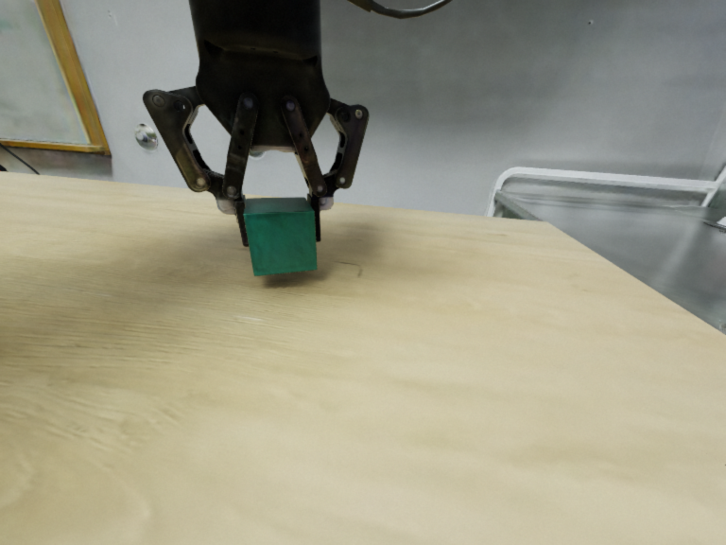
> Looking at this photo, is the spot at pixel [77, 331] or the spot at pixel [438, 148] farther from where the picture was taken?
Of the two, the spot at pixel [77, 331] and the spot at pixel [438, 148], the farther is the spot at pixel [438, 148].
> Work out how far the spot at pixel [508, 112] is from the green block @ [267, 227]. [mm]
The distance of the spot at pixel [508, 112] from the green block @ [267, 227] is about 797 mm.
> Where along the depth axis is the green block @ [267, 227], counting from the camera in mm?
From the viewpoint of this photo, the green block @ [267, 227] is 197 mm away.
